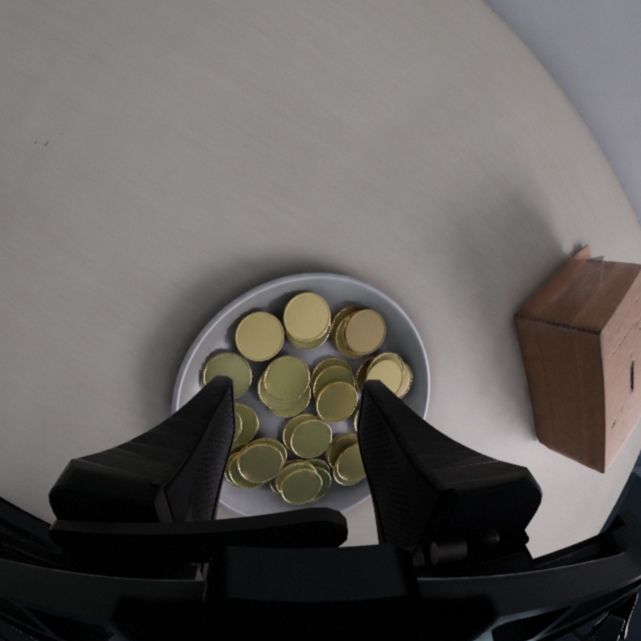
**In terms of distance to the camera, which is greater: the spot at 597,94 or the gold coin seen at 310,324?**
The spot at 597,94

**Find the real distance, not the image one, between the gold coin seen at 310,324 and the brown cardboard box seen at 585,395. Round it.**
28 cm

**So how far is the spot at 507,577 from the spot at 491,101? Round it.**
40 cm

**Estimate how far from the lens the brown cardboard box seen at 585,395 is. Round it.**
29 cm

